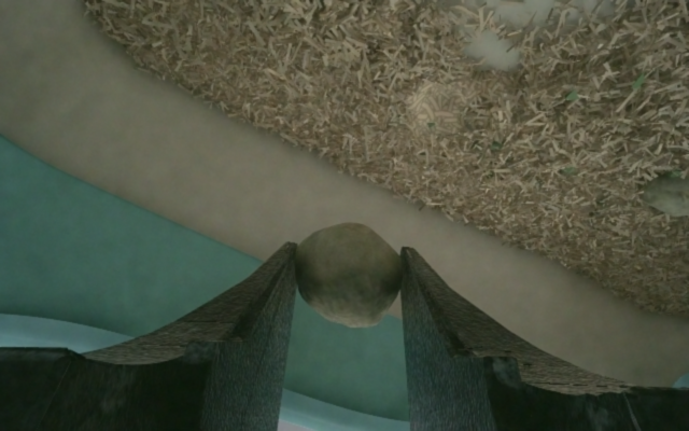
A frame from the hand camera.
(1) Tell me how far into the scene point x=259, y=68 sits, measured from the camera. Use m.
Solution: 0.209 m.
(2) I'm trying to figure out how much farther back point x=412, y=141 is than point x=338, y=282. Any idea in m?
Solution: 0.093 m.
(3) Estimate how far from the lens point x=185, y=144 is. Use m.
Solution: 0.214 m.
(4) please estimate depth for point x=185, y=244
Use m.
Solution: 0.195 m.
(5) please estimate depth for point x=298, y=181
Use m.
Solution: 0.233 m.
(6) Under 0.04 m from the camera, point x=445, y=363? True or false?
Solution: False.
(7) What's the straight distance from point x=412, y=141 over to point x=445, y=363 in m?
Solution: 0.155 m.
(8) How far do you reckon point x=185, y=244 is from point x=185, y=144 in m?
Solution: 0.051 m.
